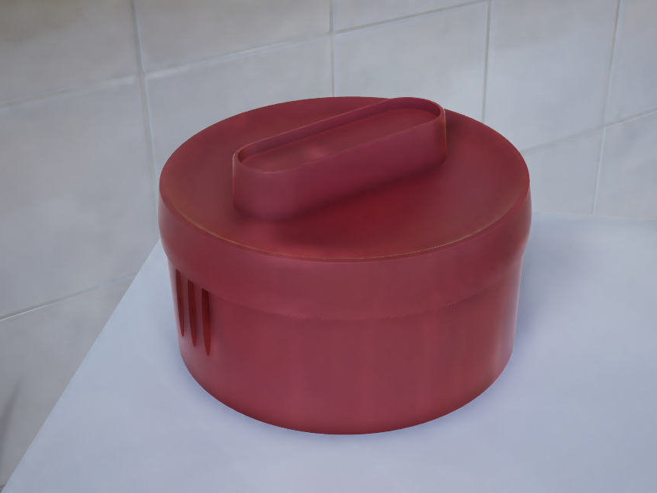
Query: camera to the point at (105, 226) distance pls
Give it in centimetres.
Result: 53.4
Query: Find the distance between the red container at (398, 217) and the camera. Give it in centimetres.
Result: 30.4
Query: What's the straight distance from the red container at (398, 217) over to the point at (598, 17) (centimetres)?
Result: 41.9
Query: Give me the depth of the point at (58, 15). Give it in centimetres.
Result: 47.4
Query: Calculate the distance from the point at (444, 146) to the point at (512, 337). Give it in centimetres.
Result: 6.6
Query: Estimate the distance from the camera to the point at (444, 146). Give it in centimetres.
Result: 33.5
